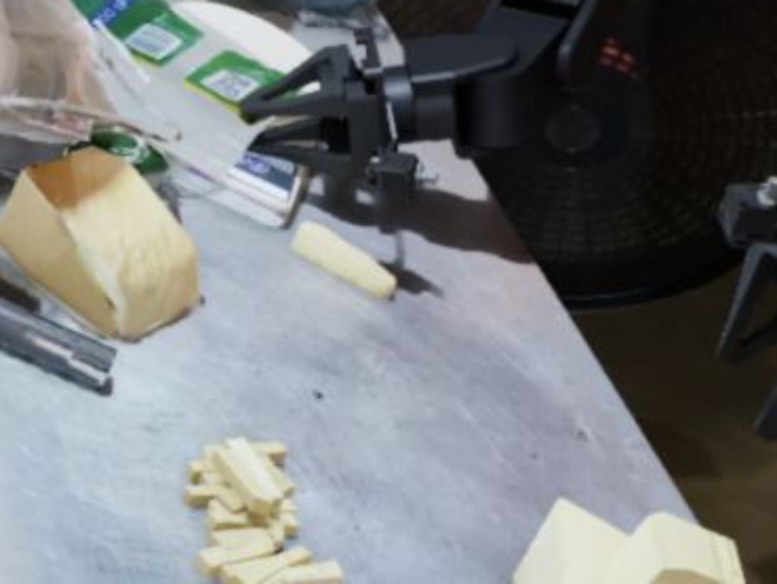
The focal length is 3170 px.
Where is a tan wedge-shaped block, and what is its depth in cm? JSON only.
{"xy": [150, 268], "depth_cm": 206.2}
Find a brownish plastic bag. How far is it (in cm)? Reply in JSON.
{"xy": [15, 41], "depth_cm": 218.0}
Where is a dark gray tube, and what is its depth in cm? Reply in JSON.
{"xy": [74, 346], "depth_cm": 196.9}
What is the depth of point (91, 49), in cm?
224.5
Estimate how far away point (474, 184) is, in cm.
240.4
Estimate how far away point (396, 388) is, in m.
2.115
